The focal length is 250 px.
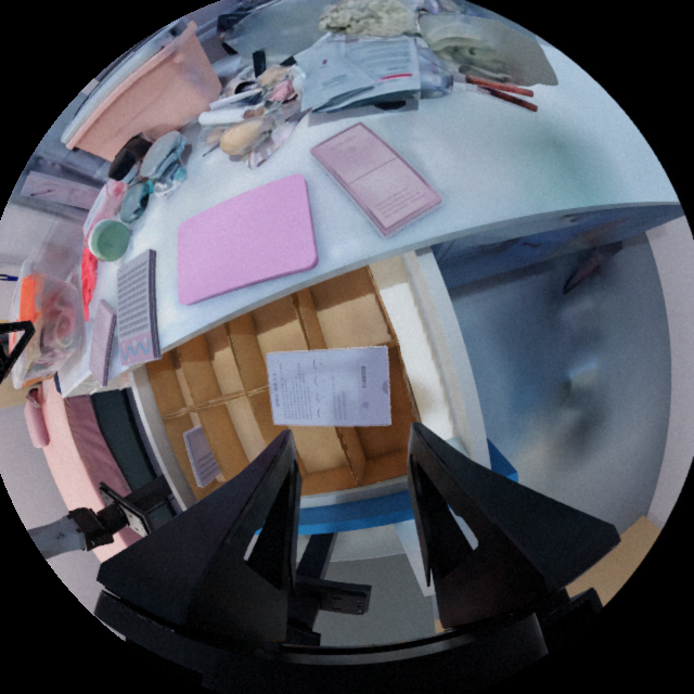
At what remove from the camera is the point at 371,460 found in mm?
394

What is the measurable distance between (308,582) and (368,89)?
2.153ft

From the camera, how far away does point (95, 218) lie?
0.259 m

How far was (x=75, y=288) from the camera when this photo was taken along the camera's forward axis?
0.336m

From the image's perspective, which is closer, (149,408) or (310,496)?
(310,496)

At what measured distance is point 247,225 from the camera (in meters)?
0.231

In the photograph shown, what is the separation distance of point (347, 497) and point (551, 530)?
1.144ft

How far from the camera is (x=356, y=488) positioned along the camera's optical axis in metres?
0.328

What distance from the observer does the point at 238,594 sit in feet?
0.100

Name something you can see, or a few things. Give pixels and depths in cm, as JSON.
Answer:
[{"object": "flat rectangular pack", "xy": [305, 401], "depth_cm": 31.4}, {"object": "flat rectangular packets", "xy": [402, 69], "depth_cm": 16.6}, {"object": "pink case", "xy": [279, 242], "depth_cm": 22.6}, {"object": "pink storage box", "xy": [167, 121], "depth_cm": 22.9}, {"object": "false eyelash pack", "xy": [129, 317], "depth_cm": 26.6}, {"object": "pink eyelash box", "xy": [350, 167], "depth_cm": 21.2}]

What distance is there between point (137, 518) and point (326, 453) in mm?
453

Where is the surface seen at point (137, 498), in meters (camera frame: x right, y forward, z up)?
(-0.503, 0.384, -0.363)

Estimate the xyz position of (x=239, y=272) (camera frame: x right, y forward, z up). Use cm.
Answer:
(-10.9, 23.5, 7.5)

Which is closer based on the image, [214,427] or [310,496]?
[310,496]

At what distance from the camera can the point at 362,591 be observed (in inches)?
9.86

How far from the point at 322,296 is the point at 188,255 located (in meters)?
0.213

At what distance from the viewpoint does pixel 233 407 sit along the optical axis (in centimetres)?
43.4

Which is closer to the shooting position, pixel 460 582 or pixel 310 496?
pixel 460 582
